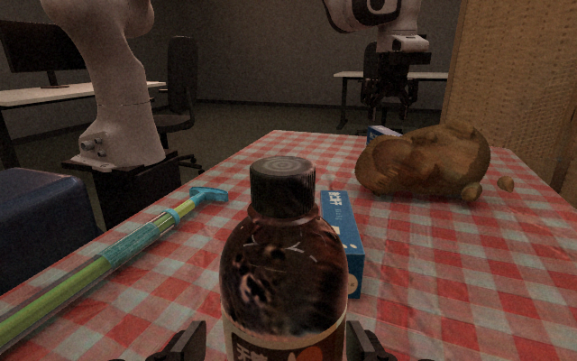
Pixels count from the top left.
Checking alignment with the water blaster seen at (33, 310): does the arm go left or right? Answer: I'd say left.
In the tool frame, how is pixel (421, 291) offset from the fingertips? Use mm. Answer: In the end effector's own frame, reaching pixel (421, 291) takes a move of 158 millimetres to the right, 30 millimetres down and 170 millimetres forward.
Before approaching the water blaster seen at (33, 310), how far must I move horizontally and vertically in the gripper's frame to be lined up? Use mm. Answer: Go 233 millimetres to the left and 29 millimetres down.
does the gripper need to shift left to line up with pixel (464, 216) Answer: No
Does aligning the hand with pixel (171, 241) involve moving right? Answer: No
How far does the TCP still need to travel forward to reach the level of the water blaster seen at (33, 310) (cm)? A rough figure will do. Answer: Looks like 11 centimetres.
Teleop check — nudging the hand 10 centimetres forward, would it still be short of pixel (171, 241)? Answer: Yes
